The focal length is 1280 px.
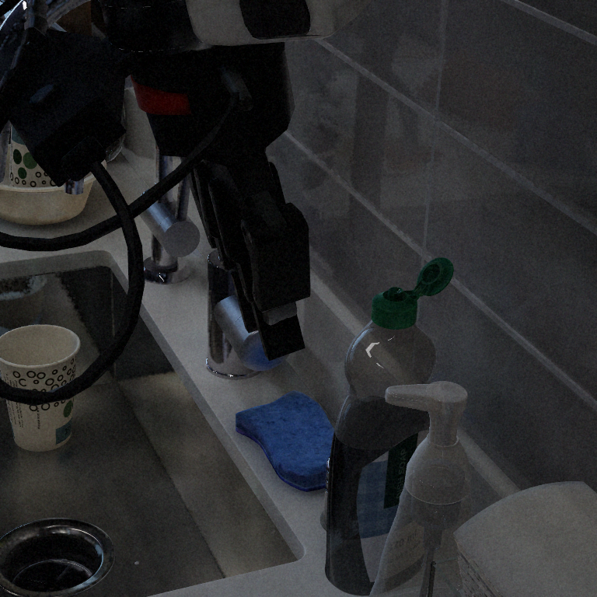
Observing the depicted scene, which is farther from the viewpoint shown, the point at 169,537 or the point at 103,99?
the point at 169,537

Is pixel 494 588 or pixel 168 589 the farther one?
pixel 168 589

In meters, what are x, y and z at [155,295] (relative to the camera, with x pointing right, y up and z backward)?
(-0.145, 0.003, -1.300)

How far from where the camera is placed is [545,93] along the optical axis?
75.4 centimetres

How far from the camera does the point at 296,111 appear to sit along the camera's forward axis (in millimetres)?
1118

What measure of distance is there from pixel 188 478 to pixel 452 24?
1.876ft

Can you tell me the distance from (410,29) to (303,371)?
14.58 inches

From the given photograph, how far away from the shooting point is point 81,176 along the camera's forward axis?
1.746 ft

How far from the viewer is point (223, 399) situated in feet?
3.701

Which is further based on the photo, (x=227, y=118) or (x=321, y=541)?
(x=321, y=541)

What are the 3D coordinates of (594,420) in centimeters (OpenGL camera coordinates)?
(17.5, -7.2, -75.9)

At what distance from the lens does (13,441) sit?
1.360 meters

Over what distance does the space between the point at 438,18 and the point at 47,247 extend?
1.446 feet

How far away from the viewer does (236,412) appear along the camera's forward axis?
1111mm

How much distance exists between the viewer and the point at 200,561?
1195 mm

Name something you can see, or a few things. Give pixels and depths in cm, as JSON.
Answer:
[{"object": "blue sponge", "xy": [301, 442], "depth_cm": 104.1}]

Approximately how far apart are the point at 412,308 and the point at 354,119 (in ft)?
0.775

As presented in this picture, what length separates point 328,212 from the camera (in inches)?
42.66
